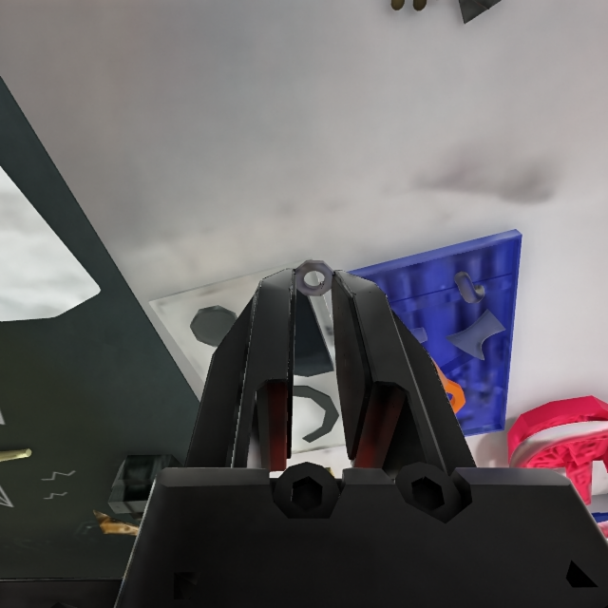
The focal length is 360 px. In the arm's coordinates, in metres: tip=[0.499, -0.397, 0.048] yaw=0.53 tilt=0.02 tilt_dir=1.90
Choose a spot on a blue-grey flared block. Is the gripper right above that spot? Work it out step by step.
Blue-grey flared block: at (470, 345)
Where the gripper would land: (309, 227)
Offset right in the picture ≈ 0.070 m
Offset up in the picture ≈ -0.046 m
Picture right, in the arm's axes = (cos(yaw), sin(yaw)) = (cos(0.53), sin(0.53)) = (0.863, 0.506)
Picture up, in the arm's axes = (-sin(yaw), cos(yaw)) = (-0.506, 0.863)
Move = offset right × picture right + offset up × picture up = 0.070 × (0.863, 0.506) + (-0.046) × (-0.506, 0.863) = (0.084, -0.004) m
Goal = tip + move = (0.499, -0.397) + (0.084, -0.004) = (0.583, -0.401) m
Distance to move = √(0.084² + (-0.004)²) = 0.084 m
Lined up (within 0.02 m)? 0.084 ≥ 0.02, so no
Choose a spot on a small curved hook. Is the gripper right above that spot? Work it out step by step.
Small curved hook: at (470, 293)
Where the gripper would land: (309, 227)
Offset right in the picture ≈ 0.065 m
Offset up in the picture ≈ -0.022 m
Picture right, in the arm's axes = (cos(yaw), sin(yaw)) = (cos(0.53), sin(0.53)) = (0.863, 0.506)
Picture up, in the arm's axes = (-sin(yaw), cos(yaw)) = (-0.506, 0.863)
Move = offset right × picture right + offset up × picture up = 0.065 × (0.863, 0.506) + (-0.022) × (-0.506, 0.863) = (0.067, 0.014) m
Goal = tip + move = (0.499, -0.397) + (0.067, 0.014) = (0.566, -0.383) m
Distance to move = √(0.067² + 0.014²) = 0.068 m
Lined up (within 0.02 m)? 0.068 ≥ 0.02, so no
